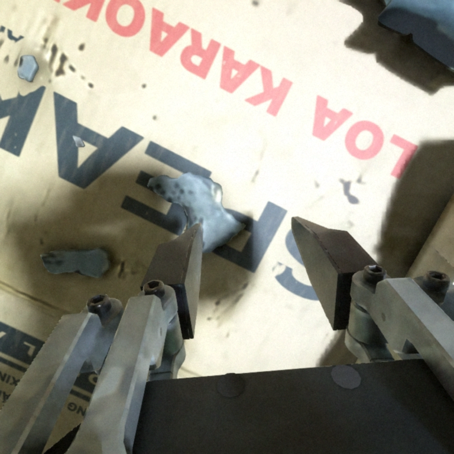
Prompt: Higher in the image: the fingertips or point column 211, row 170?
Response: point column 211, row 170

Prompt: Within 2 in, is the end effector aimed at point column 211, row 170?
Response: yes

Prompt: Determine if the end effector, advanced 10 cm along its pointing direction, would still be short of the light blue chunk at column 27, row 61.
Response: no

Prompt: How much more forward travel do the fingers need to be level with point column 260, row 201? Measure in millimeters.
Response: ~51 mm

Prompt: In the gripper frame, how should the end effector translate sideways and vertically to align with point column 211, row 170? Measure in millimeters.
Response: left: 18 mm, up: 13 mm

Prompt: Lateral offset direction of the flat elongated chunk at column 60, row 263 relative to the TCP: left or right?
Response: left

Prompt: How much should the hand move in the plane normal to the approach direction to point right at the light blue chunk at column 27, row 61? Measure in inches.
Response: left: 5.0 in, up: 3.0 in

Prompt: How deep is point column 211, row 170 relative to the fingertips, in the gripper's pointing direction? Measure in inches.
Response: ~2.3 in

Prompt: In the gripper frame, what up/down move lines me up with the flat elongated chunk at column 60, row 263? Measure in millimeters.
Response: down: 42 mm

